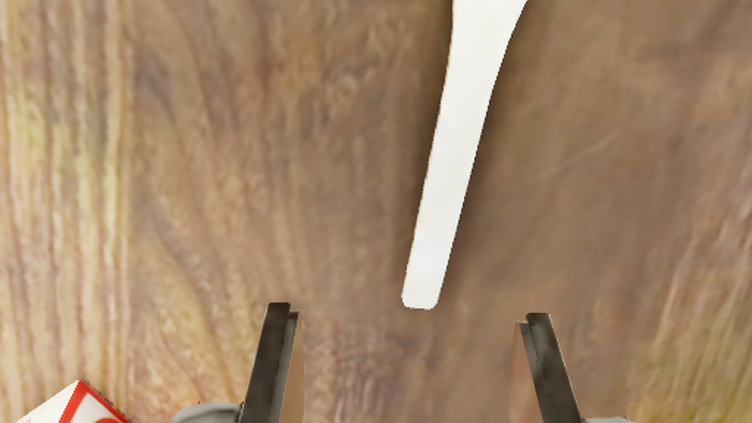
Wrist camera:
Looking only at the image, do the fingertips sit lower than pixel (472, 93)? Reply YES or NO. YES
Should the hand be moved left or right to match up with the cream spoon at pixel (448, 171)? Right
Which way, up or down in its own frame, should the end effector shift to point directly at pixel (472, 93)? Up
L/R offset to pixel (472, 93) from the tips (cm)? Right by 2 centimetres
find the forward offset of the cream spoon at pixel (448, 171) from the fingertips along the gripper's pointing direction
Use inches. Approx. 3 inches
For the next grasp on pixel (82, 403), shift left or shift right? Left
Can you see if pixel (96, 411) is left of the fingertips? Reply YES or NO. YES
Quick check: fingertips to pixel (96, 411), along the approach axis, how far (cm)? Approx. 7 centimetres
